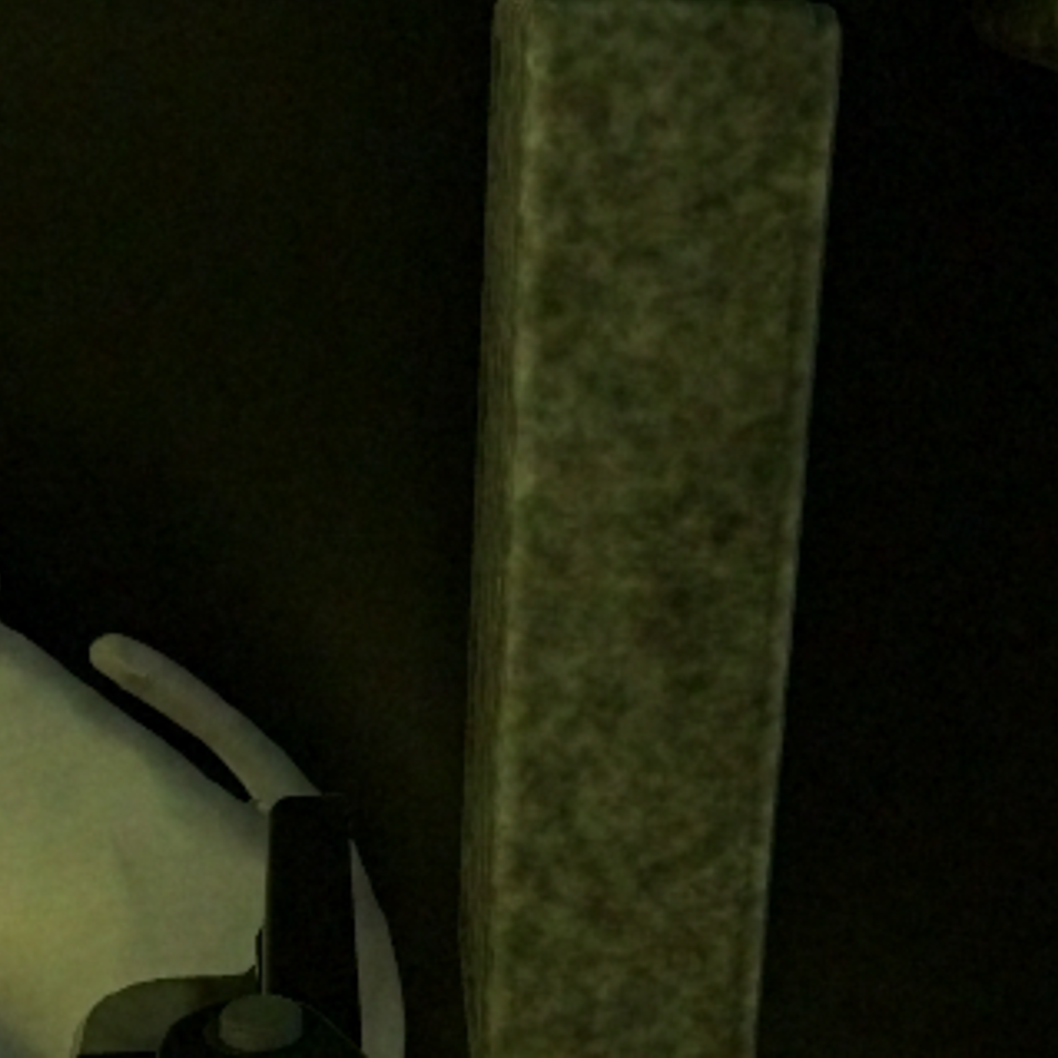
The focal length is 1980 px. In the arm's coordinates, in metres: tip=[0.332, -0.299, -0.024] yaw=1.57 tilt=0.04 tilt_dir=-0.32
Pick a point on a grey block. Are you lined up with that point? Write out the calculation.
Grey block: pixel (635, 658)
Going straight down, the gripper lands at: (640, 708)
Error right in the image ≈ -0.001 m
Error up in the image ≈ 0.005 m
Image right, in the arm's axes = (cos(yaw), sin(yaw)) = (cos(1.57), sin(1.57)) = (0.001, 1.000)
Image up, in the arm's axes = (-sin(yaw), cos(yaw)) = (-1.000, 0.001)
Move = error right * image right + error up * image up = -0.001 * (0.001, 1.000) + 0.005 * (-1.000, 0.001) = (-0.005, -0.001) m
New position = tip + move = (0.332, -0.299) + (-0.005, -0.001) = (0.327, -0.300) m
Distance to move = sqrt((-0.005)^2 + (-0.001)^2) = 0.005 m
Lined up (within 0.02 m)? 0.005 < 0.02, so yes
